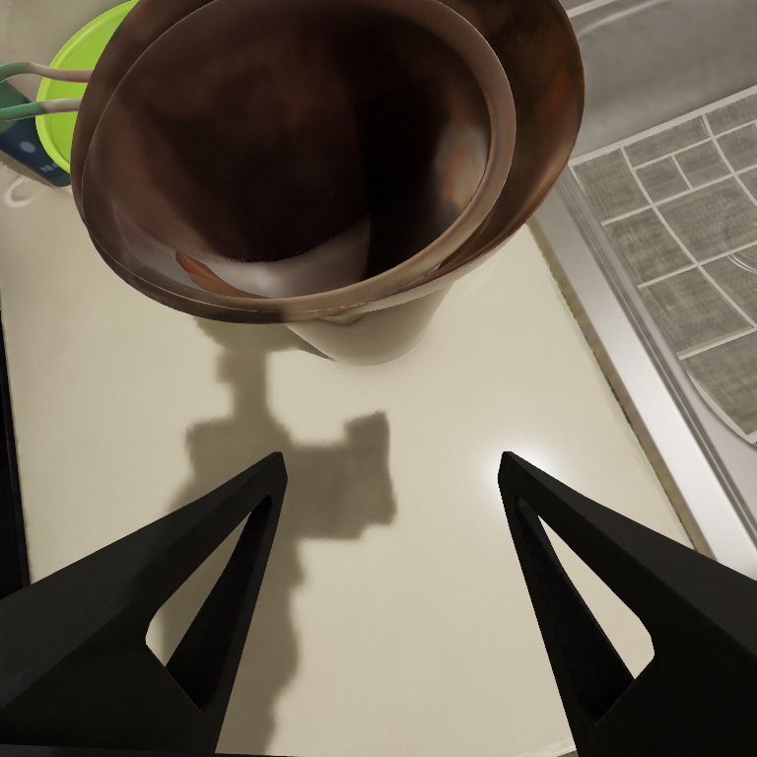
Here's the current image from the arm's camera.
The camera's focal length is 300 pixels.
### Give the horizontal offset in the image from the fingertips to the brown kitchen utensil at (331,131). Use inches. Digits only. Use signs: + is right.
-1.2

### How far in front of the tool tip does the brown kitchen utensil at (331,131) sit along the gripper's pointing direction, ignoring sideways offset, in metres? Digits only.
0.100

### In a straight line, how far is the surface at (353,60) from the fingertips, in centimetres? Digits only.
15.4

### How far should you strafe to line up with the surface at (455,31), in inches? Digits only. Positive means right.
0.7

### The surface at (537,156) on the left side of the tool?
No.

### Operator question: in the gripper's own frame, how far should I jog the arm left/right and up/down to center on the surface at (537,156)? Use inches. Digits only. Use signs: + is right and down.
1.8, -3.9

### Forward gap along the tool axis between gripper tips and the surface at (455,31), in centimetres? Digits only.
4.4

